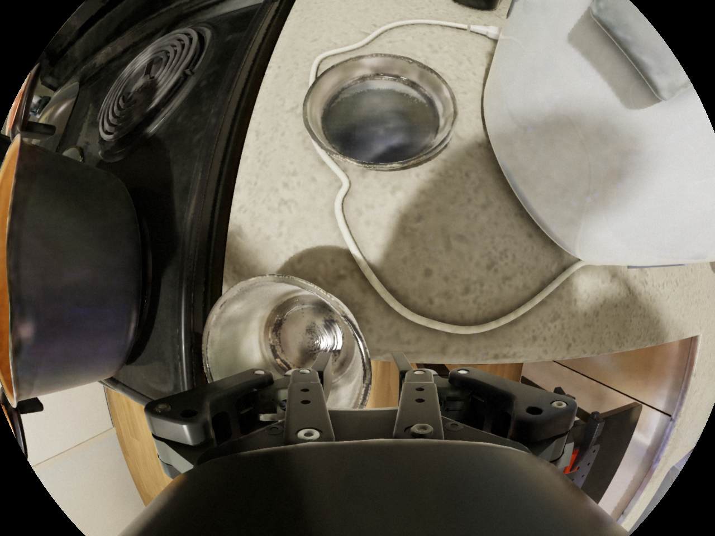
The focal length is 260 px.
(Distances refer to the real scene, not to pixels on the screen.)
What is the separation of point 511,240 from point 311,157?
0.637 ft

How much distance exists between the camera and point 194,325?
19.6 cm

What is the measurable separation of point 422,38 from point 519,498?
0.360 meters

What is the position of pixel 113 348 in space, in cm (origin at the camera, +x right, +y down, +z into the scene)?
(-20.4, 6.8, 14.6)

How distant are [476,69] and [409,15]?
0.406 feet

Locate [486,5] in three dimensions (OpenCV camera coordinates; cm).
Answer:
(18.0, -36.6, 20.1)

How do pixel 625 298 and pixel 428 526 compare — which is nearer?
pixel 428 526

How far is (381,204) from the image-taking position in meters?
0.215

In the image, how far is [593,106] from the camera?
0.238ft

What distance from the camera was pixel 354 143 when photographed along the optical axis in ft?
0.715

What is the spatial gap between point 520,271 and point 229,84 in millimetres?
329

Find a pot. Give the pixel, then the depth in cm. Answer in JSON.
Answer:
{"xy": [67, 227], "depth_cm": 9.8}

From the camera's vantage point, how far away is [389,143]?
21.5cm

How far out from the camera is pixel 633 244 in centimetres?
10.2

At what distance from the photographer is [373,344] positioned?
21.1cm

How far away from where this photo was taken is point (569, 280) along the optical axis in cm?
19.7

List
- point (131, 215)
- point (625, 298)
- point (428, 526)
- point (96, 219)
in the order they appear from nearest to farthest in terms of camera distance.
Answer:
1. point (428, 526)
2. point (96, 219)
3. point (131, 215)
4. point (625, 298)

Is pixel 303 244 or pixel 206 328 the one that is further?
pixel 303 244

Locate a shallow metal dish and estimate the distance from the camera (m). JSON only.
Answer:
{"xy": [363, 120], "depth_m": 0.218}
